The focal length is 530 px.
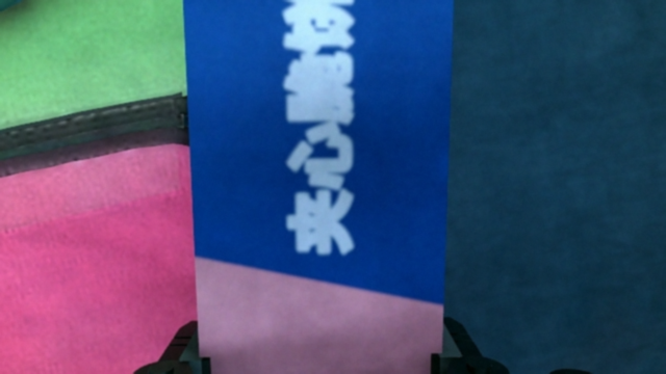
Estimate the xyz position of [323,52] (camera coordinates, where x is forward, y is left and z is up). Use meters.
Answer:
(0.107, 0.002, 0.027)

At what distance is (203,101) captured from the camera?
10.8 centimetres

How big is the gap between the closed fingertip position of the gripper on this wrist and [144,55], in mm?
128

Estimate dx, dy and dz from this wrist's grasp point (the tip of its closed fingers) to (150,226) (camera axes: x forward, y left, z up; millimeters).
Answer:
(64, 70, 27)

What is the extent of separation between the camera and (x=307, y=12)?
0.106m

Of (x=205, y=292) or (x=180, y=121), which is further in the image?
(x=180, y=121)

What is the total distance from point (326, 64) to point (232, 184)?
1.23 inches

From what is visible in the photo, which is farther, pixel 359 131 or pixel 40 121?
pixel 40 121

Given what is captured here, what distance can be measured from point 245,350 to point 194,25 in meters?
0.069

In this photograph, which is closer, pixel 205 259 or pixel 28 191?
pixel 205 259

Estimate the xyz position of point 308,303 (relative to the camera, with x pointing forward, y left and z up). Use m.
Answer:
(0.115, 0.005, -0.025)

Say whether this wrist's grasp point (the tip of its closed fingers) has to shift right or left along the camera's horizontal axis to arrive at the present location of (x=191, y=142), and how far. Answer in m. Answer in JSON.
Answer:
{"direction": "left", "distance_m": 0.026}

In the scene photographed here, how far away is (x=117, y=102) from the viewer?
0.205 meters

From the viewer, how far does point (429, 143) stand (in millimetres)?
110

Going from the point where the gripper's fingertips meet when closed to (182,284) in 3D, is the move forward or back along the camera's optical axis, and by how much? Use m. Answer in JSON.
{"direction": "forward", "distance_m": 0.068}

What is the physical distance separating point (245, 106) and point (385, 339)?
58mm

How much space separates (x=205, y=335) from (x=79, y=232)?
0.123 meters

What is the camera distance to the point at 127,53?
0.664 ft

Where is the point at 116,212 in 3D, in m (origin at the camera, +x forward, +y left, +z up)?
(0.212, 0.086, -0.010)

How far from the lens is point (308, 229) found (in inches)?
4.42

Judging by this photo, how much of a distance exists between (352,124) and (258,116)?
0.76 inches

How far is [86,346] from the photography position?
0.720 ft

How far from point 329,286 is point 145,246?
0.409 feet

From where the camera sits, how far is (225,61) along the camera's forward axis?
107mm

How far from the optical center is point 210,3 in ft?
0.344
